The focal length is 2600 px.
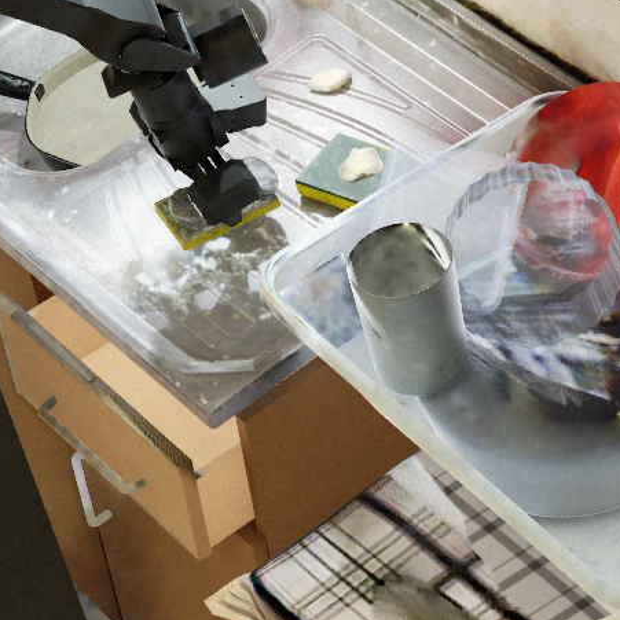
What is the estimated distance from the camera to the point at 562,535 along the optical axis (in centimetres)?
236.0

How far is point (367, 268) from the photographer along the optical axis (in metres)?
2.325

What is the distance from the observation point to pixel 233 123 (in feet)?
8.153

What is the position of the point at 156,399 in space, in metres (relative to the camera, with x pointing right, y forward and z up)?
(-0.161, 2.705, -0.093)

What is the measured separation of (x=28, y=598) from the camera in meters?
2.812

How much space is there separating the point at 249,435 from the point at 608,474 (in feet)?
1.186

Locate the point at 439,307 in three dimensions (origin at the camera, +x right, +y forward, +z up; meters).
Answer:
(0.113, 2.269, 0.002)

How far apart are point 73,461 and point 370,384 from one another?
2.059 feet

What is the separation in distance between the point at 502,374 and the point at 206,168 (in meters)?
0.362

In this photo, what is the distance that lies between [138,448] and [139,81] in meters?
0.365

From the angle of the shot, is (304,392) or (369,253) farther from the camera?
(304,392)

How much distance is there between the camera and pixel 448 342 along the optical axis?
90.75 inches

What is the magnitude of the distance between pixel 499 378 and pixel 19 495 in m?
0.622

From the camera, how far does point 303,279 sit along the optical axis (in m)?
2.339

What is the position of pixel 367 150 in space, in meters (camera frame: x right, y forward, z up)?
(0.057, 2.587, 0.158)

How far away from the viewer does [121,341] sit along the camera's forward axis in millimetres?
2488

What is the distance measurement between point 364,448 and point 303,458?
85 mm

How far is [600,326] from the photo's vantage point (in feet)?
7.767

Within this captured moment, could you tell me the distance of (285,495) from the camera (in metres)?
2.553
